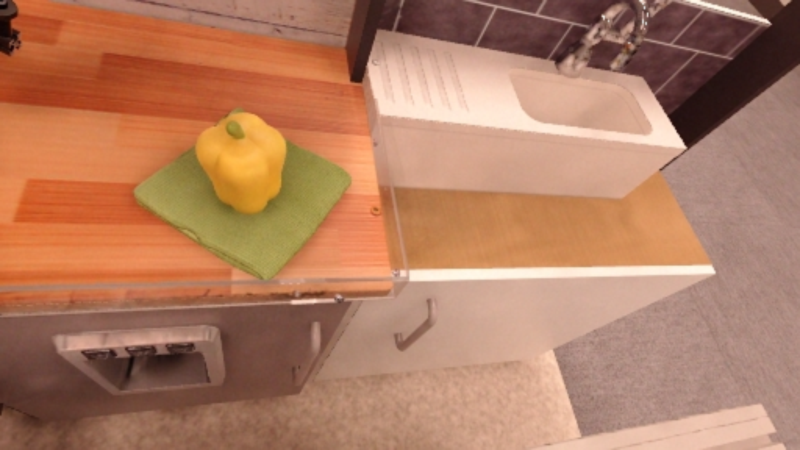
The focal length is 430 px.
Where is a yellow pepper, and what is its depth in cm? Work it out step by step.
Position in the image: (253, 150)
Opposite edges: (224, 118), (268, 201)
Apparent span = sqrt((268 - 224)**2 + (201 - 118)**2) = 94 px
True span ~ 5.7 cm
Distance from the camera = focal length * true span / apparent span = 430 * 5.7 / 94 = 26.1 cm
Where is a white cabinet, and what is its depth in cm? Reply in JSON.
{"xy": [491, 300], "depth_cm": 48.5}
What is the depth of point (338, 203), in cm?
31.8
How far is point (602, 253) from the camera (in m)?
0.49
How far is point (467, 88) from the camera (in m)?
0.41
